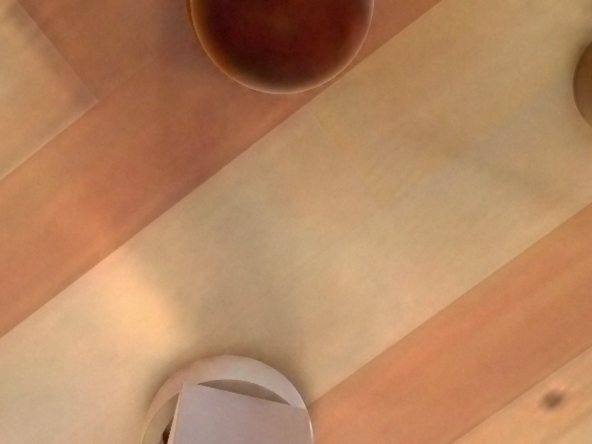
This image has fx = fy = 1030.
The camera is separated from the wooden ring at column 261, row 385 by 23 cm.
In this image, the depth of point column 432, row 208 is roughly 24 cm.
Point column 297, row 80 sits 17 cm from the camera.
